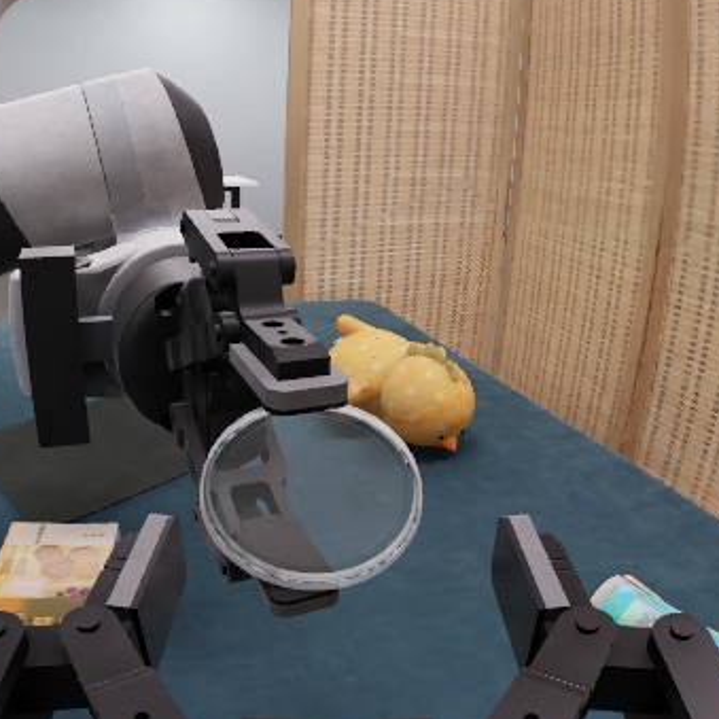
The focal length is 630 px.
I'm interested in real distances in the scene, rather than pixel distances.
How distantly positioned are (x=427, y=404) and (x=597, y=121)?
0.68 metres

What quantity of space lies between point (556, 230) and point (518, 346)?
276 mm

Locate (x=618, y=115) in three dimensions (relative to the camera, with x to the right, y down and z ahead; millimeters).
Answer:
(429, -387, 913)

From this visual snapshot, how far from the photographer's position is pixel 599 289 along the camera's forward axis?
1.01 meters

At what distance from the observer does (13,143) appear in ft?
0.93

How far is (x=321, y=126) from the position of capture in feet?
3.65

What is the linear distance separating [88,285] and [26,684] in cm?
21.5

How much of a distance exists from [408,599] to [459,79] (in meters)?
1.05

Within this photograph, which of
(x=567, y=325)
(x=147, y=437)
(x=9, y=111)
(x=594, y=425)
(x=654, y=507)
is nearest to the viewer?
(x=9, y=111)

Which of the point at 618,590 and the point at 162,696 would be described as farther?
the point at 618,590

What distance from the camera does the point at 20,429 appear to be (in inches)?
24.05

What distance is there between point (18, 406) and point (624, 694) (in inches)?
28.46

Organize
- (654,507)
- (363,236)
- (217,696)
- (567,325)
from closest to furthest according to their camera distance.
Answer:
(217,696) → (654,507) → (567,325) → (363,236)

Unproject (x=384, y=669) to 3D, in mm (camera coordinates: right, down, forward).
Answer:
(17, 195, 362)

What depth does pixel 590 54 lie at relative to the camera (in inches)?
37.80

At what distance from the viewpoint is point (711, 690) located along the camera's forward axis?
0.09m

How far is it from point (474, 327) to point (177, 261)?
44.93 inches

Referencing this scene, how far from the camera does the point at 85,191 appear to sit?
0.31 meters

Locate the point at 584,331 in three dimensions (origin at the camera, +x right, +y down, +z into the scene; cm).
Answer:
(39.7, -4.2, 106.1)

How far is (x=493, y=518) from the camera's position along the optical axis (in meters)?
0.53

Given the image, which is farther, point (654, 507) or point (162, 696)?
point (654, 507)

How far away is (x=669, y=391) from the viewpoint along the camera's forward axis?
86.8 cm
